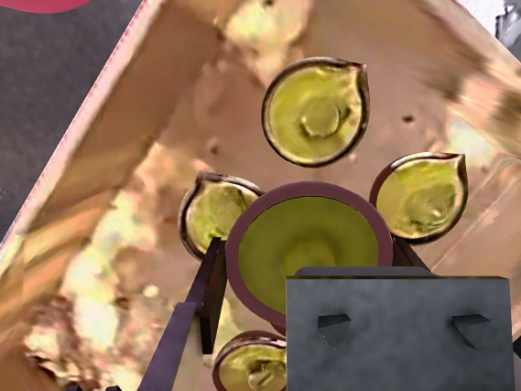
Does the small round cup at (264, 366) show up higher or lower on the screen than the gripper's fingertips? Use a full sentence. The small round cup at (264, 366) is lower in the image.
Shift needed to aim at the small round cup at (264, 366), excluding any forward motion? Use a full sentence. The end effector points straight at the small round cup at (264, 366) after shifting 2.2 centimetres left and 15.2 centimetres down.
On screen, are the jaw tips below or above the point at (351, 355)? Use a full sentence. The jaw tips appear above the point at (351, 355) in the camera image.
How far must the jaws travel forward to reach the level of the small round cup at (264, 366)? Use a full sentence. The fingertips would draw level with the small round cup at (264, 366) after a forward move of 7.7 centimetres.
